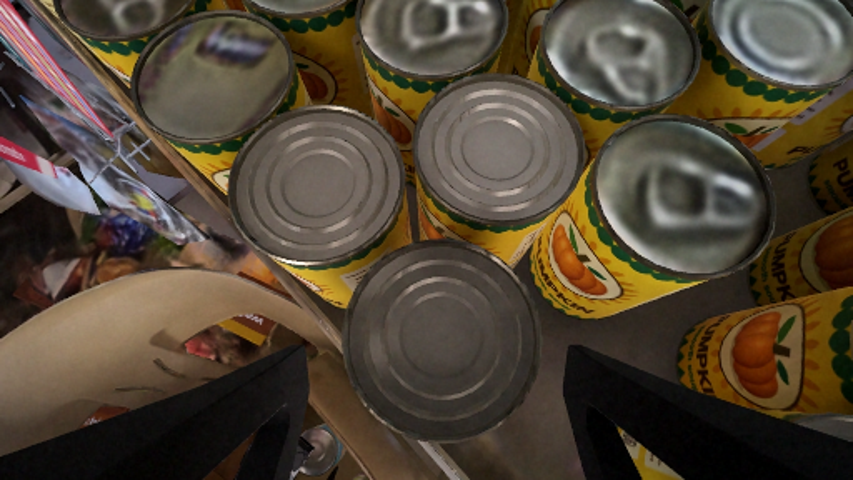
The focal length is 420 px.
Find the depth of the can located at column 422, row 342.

11.7 cm

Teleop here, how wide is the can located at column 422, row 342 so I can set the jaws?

5.4 cm

